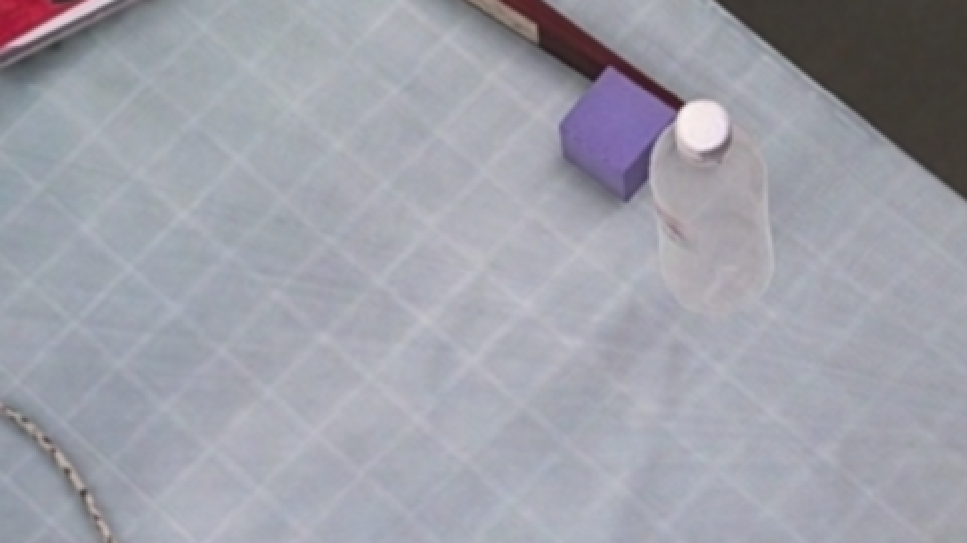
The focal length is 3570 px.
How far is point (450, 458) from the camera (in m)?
2.12
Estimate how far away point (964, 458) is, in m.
2.12
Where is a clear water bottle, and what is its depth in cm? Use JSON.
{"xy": [723, 201], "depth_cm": 198.1}
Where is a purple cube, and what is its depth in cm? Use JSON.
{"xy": [589, 132], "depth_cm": 213.6}
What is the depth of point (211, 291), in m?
2.16
